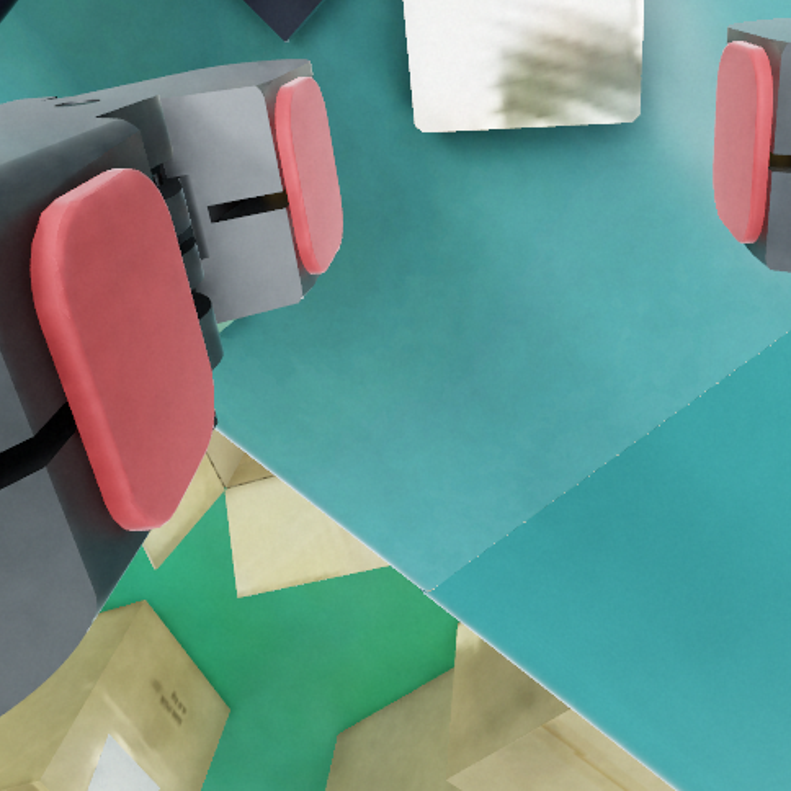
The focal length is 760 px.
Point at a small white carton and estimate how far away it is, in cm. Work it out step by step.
Pixel: (492, 23)
Edges: (405, 18), (643, 3)
Apparent size = sqrt((643 - 405)^2 + (18 - 3)^2) = 238 px
Physical size ≈ 5.9 cm
Distance = focal length * physical size / apparent size = 760 * 5.9 / 238 = 18.8 cm
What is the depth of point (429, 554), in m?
0.289
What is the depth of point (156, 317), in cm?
7.9
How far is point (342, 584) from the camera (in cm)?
130.7
